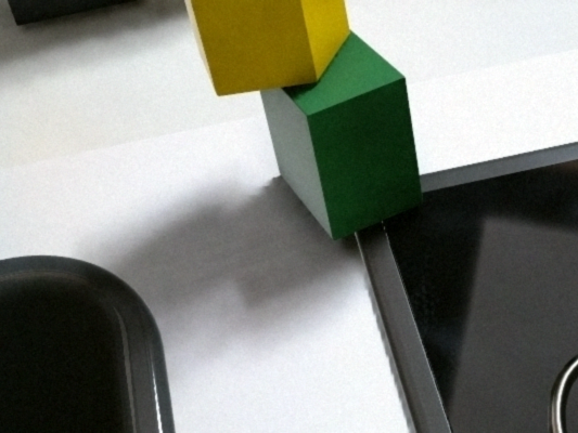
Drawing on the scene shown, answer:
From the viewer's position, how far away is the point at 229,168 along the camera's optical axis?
30.6cm

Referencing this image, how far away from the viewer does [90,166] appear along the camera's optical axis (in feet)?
1.028

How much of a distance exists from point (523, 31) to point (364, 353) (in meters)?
0.299

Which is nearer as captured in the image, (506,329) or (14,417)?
(506,329)

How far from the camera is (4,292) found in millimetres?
280

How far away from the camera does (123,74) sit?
1.733 feet

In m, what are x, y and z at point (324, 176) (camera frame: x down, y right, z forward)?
(-0.010, 0.009, 0.262)

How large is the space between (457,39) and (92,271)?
0.289 meters

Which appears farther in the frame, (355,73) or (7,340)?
(7,340)

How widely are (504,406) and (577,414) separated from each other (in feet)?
0.051

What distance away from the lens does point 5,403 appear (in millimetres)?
299

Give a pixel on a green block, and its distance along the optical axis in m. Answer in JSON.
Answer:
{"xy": [328, 160], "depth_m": 0.259}

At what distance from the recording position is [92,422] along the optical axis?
29.5 centimetres

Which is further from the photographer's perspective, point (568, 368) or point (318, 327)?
point (318, 327)

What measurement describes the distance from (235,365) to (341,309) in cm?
3.0

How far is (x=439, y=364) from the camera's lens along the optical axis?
247mm

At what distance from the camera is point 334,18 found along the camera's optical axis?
266 millimetres

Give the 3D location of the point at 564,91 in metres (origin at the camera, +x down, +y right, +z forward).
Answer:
(-0.036, 0.080, 0.311)
